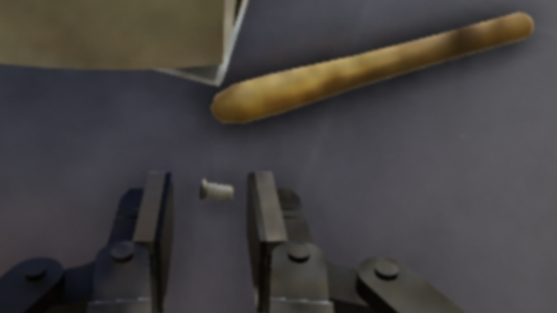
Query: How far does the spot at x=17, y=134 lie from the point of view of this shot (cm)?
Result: 20.4 cm
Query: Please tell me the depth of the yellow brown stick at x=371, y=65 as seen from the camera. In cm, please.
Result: 20.7 cm
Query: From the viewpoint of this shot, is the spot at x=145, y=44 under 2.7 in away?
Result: no
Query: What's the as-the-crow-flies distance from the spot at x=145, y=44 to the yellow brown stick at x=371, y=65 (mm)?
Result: 98 mm
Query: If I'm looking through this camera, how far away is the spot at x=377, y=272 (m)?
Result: 0.137 m
